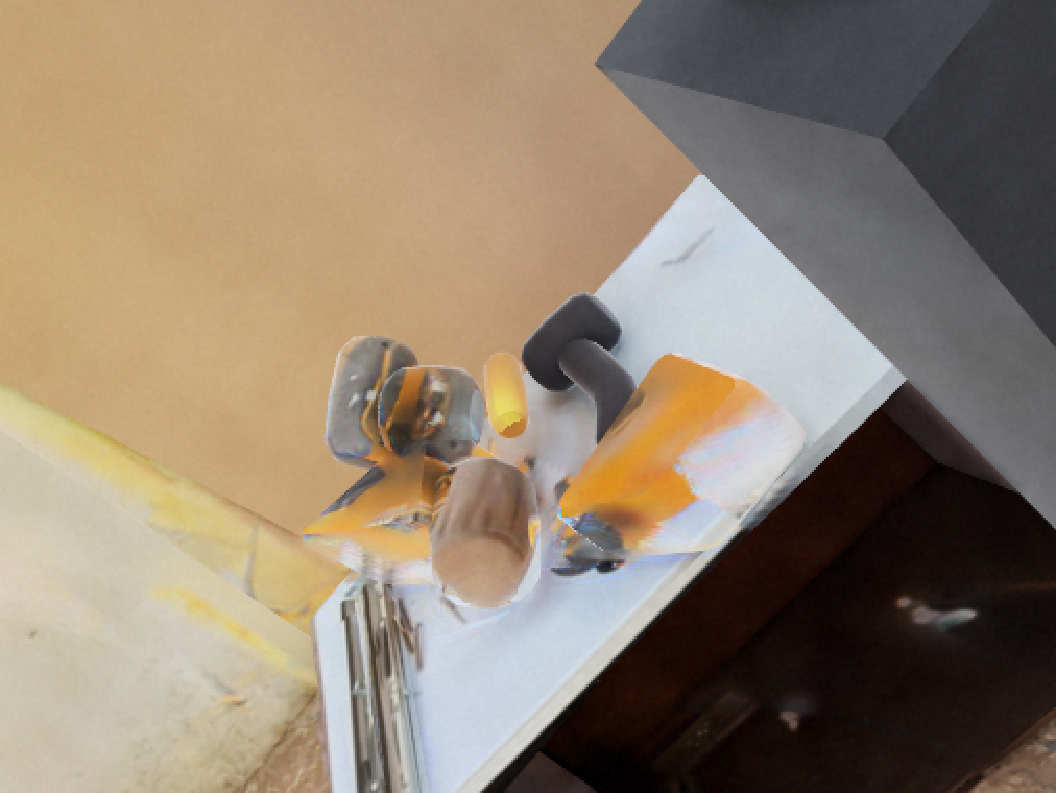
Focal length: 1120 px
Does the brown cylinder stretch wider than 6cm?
Yes.
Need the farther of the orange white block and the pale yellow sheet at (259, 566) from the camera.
The pale yellow sheet.
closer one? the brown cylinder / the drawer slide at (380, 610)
The brown cylinder.
